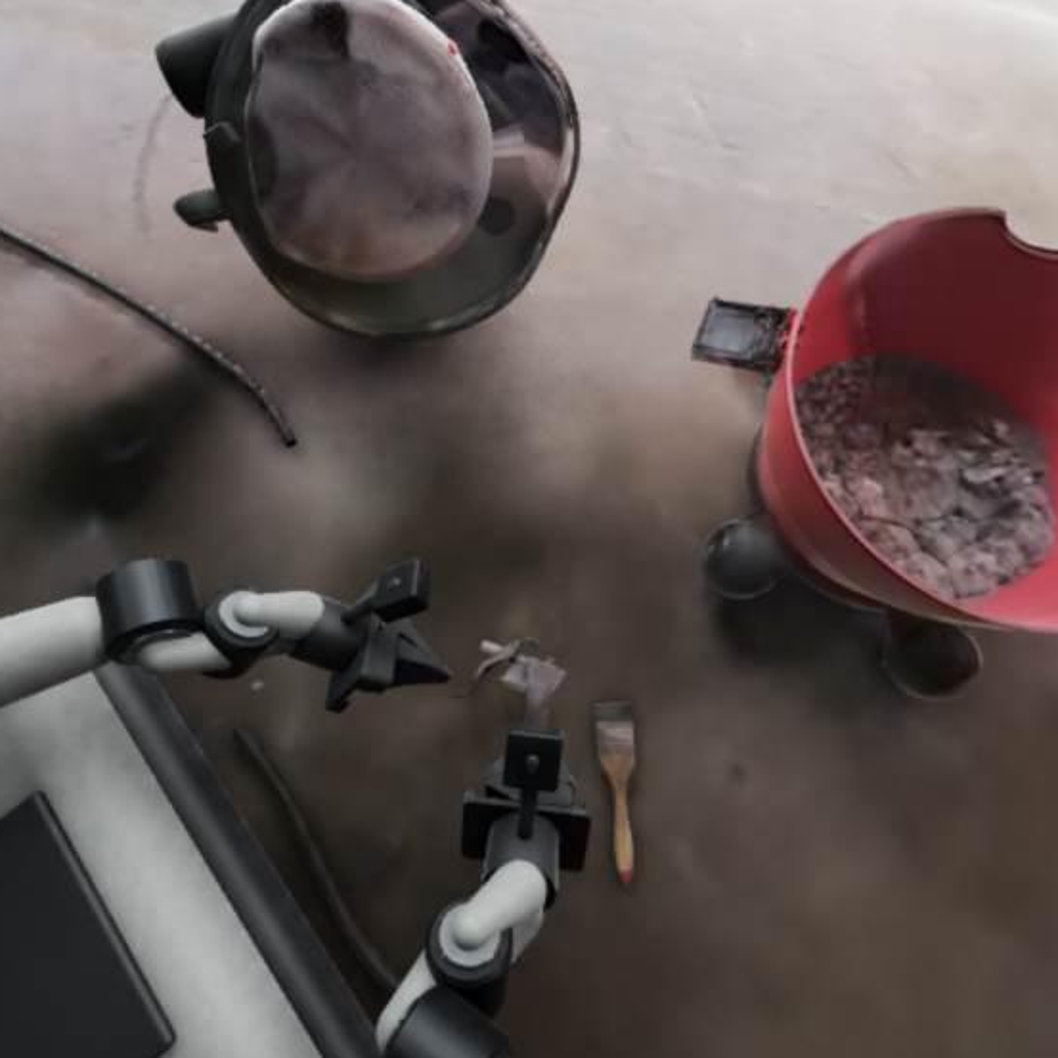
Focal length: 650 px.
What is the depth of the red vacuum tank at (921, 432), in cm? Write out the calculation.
Actual size ~ 44.2 cm
Endpoints: (921, 212), (921, 697)
Size in pixels = 697 - 212 = 485 px
Distance = focal length * actual size / size in pixels = 650 * 44.2 / 485 = 59.2 cm
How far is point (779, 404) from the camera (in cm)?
51.9
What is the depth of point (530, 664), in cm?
63.2
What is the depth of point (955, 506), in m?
0.645
